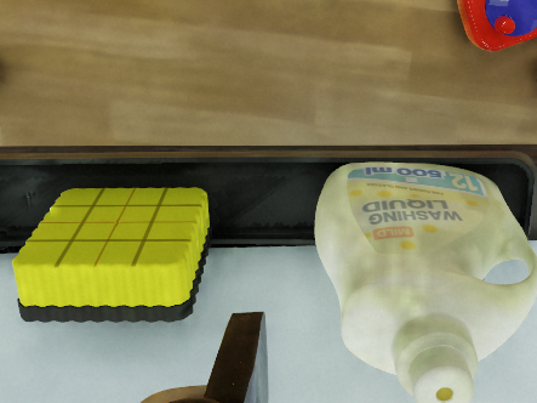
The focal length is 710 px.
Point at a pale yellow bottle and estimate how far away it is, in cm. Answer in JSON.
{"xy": [440, 314], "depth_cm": 16.8}
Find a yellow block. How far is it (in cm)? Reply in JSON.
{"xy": [116, 230], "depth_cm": 22.0}
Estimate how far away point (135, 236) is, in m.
0.216
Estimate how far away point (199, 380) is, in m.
0.231
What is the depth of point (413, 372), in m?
0.160
